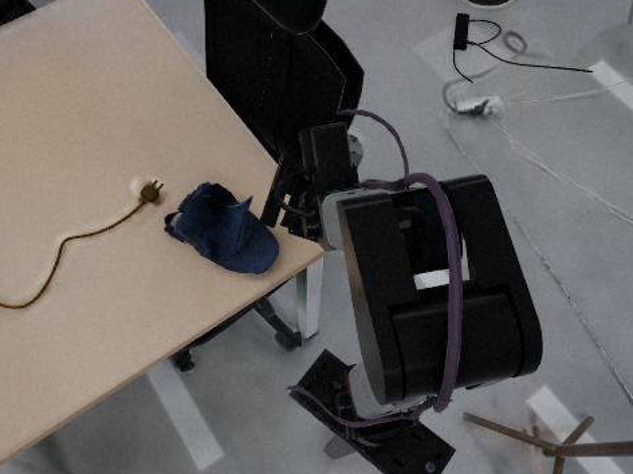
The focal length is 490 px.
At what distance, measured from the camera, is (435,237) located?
0.317 m

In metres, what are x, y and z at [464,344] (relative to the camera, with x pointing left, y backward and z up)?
(-0.080, -0.267, -0.059)

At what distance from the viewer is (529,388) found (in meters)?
1.602

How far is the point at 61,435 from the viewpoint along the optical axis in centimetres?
150.1

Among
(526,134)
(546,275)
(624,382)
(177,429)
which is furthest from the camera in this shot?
(526,134)

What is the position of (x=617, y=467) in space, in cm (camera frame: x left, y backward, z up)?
(-91.8, -150.4, -70.8)

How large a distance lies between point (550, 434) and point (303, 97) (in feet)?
4.227

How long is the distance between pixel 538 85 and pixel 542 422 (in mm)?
1385

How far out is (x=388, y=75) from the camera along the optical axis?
2173 millimetres

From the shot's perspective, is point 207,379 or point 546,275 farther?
point 546,275

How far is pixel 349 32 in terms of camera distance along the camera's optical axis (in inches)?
89.73

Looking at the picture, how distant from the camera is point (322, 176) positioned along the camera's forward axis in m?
0.552

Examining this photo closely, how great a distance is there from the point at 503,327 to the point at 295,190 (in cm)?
43.5

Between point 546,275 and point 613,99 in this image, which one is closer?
point 546,275

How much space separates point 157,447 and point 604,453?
4.030 ft

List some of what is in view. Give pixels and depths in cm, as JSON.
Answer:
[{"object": "white power strip", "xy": [484, 106], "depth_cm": 207.0}, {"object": "brown wooden coat rack", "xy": [567, 451], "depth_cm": 128.1}, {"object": "black power adapter", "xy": [462, 36], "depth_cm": 223.7}, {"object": "navy blue cap", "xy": [252, 252], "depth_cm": 96.7}]

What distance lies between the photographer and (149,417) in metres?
1.533

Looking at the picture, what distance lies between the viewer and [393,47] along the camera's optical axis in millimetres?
2244
